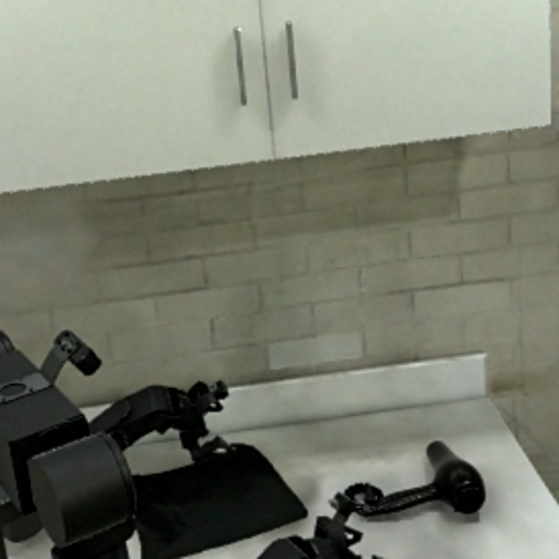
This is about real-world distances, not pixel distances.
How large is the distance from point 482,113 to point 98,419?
0.88 meters

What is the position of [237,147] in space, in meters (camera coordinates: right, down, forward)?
(-0.066, -0.208, 1.697)

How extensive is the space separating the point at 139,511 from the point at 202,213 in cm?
58.9

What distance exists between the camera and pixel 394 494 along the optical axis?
204.6 centimetres

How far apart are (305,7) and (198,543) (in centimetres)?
98.3

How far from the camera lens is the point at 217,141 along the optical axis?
1.69 metres

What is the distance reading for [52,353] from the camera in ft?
5.28

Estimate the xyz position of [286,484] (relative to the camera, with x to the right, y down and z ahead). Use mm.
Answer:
(12, 396, 2159)

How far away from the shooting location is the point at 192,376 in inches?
91.13

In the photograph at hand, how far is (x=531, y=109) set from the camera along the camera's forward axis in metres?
1.73

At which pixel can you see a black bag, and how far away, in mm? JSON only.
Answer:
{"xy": [188, 506], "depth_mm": 2102}

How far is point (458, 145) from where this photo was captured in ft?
7.19

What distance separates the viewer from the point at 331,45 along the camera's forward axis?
1.65 m

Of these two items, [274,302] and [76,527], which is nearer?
[76,527]

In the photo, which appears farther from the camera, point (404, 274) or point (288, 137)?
point (404, 274)

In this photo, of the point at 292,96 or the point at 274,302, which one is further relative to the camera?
the point at 274,302

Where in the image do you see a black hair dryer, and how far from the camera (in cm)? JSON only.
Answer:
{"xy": [464, 482], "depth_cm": 199.4}

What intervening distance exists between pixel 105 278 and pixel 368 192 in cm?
56.4

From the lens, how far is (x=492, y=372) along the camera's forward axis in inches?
94.72
